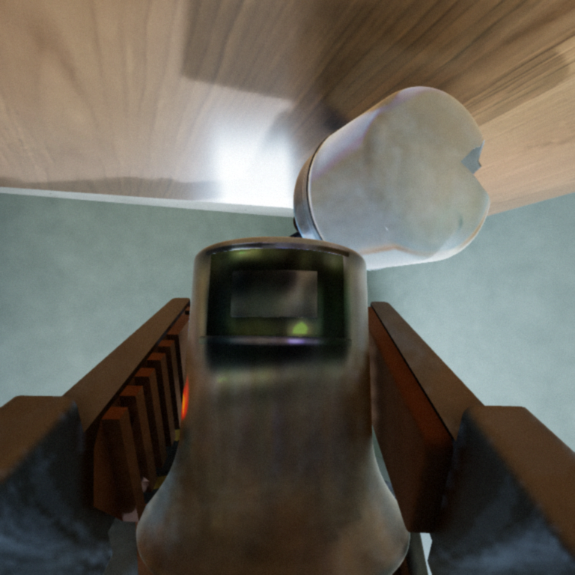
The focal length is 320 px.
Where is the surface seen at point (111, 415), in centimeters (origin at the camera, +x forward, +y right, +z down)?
(3.6, -2.0, 1.4)

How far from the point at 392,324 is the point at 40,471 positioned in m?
0.05

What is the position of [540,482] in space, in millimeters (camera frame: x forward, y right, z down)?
(24, 19, 15)

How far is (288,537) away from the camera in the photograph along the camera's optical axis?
38 millimetres

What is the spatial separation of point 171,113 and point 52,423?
199 mm

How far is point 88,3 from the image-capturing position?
118mm

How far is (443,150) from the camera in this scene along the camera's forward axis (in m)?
0.15

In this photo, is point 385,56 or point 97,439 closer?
point 97,439

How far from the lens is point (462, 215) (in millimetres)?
164

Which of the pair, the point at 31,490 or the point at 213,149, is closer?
the point at 31,490

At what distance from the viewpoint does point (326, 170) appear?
182 mm

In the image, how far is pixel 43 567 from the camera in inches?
1.14

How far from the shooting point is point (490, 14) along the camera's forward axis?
13.7 centimetres

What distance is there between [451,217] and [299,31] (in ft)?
0.36

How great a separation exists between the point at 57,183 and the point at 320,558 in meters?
0.33

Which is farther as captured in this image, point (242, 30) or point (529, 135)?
point (529, 135)

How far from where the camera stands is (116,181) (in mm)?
276

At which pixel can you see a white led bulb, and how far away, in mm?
(427, 139), 152 mm
